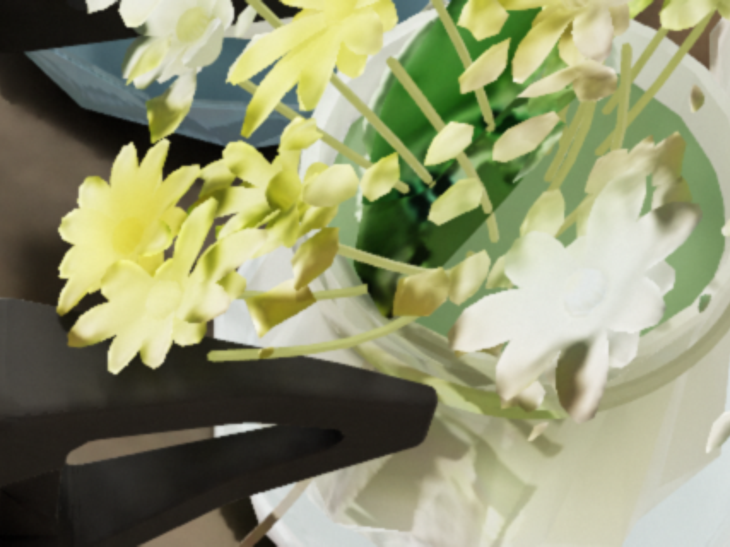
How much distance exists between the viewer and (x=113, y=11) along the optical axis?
0.48 meters

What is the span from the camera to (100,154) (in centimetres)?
54.3

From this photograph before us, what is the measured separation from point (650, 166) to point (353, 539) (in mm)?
173

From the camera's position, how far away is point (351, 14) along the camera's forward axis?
0.35 m

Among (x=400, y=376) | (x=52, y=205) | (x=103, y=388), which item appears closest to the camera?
(x=103, y=388)

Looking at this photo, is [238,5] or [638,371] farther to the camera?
[238,5]

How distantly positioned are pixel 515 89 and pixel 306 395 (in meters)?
0.06

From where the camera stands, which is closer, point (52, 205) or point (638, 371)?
point (638, 371)

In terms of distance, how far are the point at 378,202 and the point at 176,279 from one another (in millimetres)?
72

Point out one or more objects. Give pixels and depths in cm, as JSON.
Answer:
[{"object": "white pot", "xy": [429, 235], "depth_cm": 42.5}]

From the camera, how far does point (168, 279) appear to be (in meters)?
0.37

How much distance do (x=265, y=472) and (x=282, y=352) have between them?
4.1 centimetres

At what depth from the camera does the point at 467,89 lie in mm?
347

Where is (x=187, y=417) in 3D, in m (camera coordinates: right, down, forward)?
(-0.027, 0.022, 0.399)

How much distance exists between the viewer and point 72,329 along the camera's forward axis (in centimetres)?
37.6

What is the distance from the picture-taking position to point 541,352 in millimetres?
336

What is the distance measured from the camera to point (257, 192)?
37.3 cm

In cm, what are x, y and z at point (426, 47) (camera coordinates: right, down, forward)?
(1.0, -3.9, 44.7)
